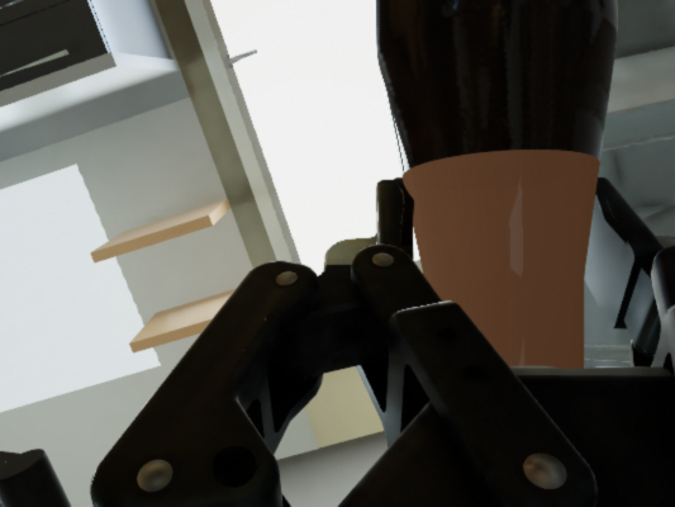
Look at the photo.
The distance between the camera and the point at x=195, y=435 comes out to 8.7 cm.
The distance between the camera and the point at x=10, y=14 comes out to 169.7 cm.
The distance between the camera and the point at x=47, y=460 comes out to 39.4 cm.
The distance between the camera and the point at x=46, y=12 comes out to 169.3 cm.
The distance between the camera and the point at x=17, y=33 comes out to 171.0 cm.
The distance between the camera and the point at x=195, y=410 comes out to 9.1 cm.
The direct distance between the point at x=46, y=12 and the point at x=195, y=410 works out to 189.3 cm.
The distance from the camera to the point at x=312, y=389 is 12.7 cm.
